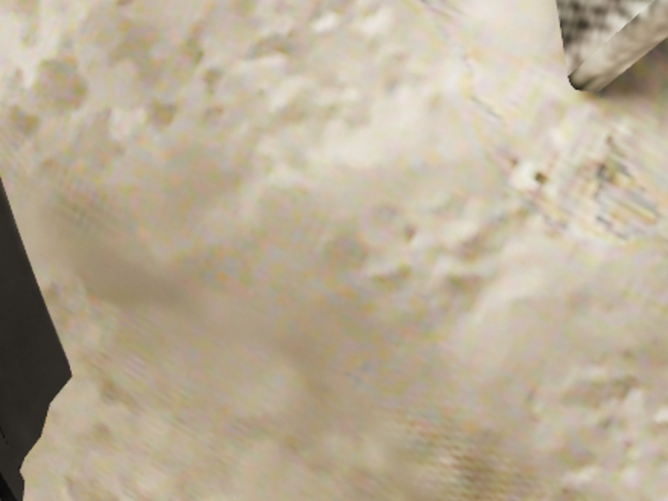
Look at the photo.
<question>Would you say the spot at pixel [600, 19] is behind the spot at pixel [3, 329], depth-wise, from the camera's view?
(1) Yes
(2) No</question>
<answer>(1) Yes</answer>
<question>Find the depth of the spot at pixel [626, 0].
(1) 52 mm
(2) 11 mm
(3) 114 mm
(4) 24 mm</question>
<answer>(3) 114 mm</answer>
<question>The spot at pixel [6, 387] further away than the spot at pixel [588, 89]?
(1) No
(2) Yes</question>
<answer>(1) No</answer>
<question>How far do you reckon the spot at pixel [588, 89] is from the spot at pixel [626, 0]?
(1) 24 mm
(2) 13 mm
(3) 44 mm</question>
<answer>(1) 24 mm</answer>
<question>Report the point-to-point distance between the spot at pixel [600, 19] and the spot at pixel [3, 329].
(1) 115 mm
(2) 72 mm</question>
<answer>(1) 115 mm</answer>
